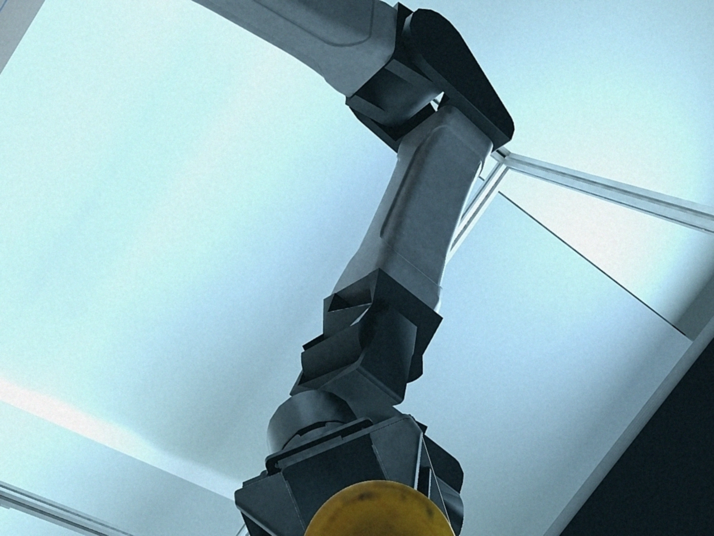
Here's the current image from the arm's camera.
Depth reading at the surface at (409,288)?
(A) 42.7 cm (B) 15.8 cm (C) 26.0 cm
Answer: A
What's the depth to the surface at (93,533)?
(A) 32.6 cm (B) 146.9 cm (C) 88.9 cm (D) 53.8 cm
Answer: B
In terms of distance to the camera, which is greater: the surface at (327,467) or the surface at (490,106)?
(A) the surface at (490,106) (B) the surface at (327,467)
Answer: A
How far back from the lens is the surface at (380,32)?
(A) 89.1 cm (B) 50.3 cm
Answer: B
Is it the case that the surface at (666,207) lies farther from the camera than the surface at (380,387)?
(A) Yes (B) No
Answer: A
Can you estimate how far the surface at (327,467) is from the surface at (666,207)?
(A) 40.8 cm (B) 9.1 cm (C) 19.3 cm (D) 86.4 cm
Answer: D
